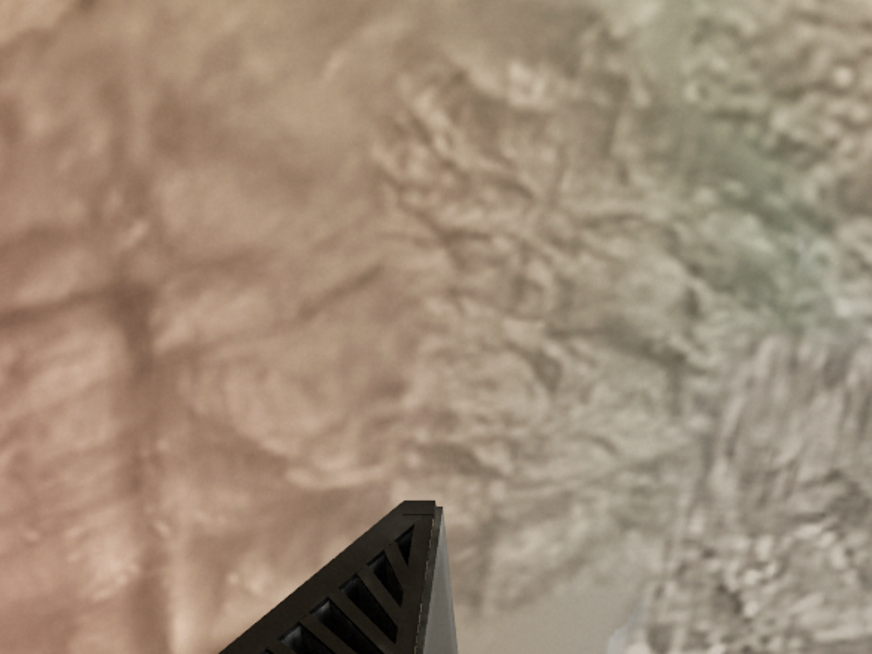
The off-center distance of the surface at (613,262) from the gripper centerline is 0.012 meters to the left.
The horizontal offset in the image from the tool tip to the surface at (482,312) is 0.027 meters to the left.
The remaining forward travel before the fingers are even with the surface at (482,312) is 0.061 meters.
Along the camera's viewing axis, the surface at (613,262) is 0.210 meters out.
